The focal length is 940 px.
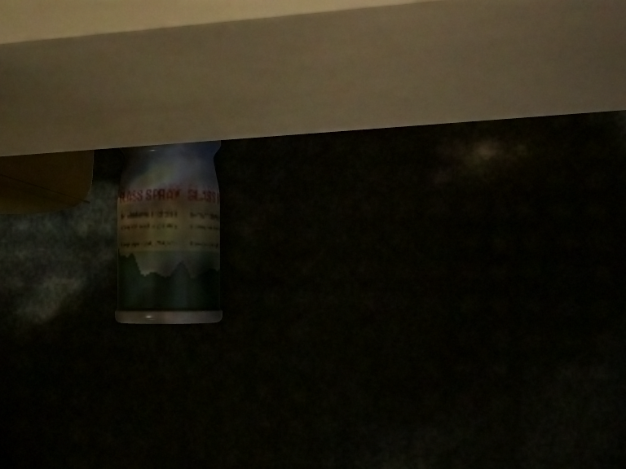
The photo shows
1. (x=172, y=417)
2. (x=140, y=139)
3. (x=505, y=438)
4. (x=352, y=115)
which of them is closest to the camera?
(x=352, y=115)

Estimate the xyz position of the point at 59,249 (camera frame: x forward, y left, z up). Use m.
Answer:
(0.822, 0.222, -0.013)

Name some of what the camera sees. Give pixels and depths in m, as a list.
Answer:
- spray bottle [152,238]: 0.725 m

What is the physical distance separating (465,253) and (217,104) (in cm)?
56.0

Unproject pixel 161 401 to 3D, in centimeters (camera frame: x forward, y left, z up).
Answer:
(79.7, 12.9, -14.2)

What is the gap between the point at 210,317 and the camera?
73.6 cm

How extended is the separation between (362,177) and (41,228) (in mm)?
287

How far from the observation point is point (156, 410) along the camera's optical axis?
2.616 ft

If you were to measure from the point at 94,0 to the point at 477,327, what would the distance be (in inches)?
24.84

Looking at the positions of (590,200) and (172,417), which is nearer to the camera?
(590,200)

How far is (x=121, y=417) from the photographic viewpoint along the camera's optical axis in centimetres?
80.3

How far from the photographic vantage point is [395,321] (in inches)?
30.20

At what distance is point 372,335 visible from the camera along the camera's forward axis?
2.525 ft

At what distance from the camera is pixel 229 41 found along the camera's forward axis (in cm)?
17.1

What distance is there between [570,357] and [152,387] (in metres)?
0.346

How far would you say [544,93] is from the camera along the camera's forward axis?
0.735 ft

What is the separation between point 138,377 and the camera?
80.2cm

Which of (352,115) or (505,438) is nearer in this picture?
(352,115)
